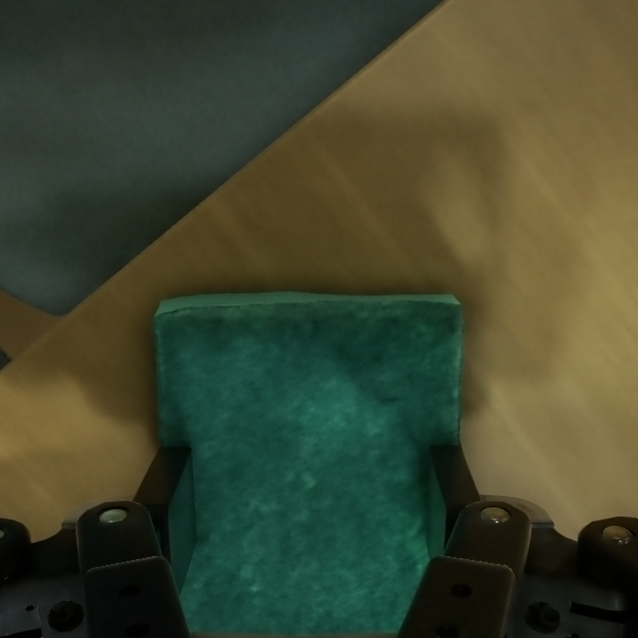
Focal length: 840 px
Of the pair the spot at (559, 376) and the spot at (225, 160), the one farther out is the spot at (225, 160).
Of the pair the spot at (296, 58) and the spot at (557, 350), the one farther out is the spot at (296, 58).
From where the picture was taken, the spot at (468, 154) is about 16.9 cm away.
